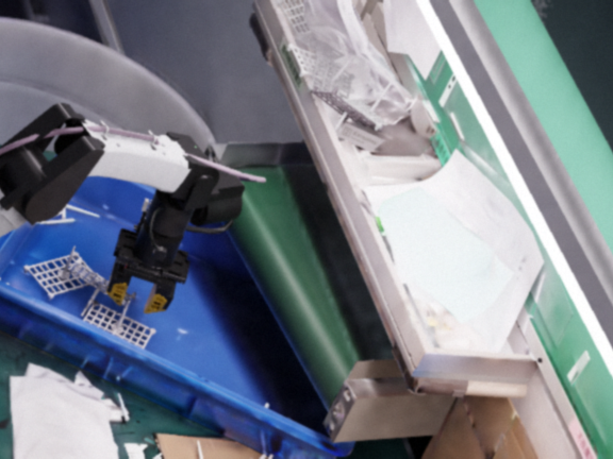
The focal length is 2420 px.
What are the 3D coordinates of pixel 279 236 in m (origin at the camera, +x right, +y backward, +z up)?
(-0.038, -3.346, -0.010)

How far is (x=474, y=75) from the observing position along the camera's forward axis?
2.77 metres

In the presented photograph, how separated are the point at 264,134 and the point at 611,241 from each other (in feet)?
3.68

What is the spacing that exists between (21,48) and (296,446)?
4.029 ft

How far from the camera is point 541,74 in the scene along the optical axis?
3.09 m

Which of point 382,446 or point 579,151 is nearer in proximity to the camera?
point 579,151

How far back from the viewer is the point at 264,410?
3213mm

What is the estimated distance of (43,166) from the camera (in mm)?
2979

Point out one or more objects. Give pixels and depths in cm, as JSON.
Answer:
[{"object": "sheet", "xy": [435, 241], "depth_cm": 314.3}]

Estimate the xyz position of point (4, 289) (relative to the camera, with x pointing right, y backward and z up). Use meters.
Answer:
(-0.400, -3.210, -0.080)

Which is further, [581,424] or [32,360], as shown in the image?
[32,360]

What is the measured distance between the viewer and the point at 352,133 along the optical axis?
3292 millimetres

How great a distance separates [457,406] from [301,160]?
0.48 metres

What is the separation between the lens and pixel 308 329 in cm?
324.4

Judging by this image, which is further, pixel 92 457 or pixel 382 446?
pixel 382 446

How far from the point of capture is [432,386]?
3.02 metres

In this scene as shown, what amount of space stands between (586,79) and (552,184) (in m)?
0.41

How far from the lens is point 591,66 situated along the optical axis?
9.773ft
